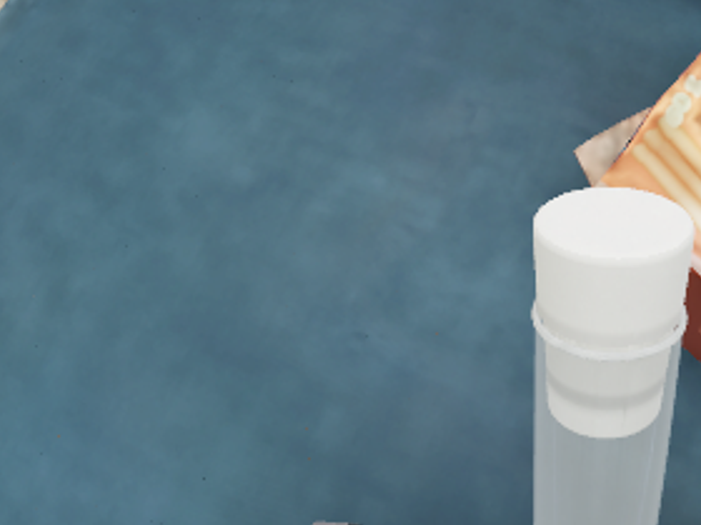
camera-nearest of the point at (1, 348) and the point at (644, 173) - the point at (644, 173)
camera depth of the point at (464, 288) - 26.3 cm
the point at (299, 291) depth estimate - 27.2 cm
the point at (131, 421) distance from lens - 26.5 cm
estimated depth of the point at (163, 258) - 28.5 cm
the point at (96, 238) z-depth - 29.3 cm
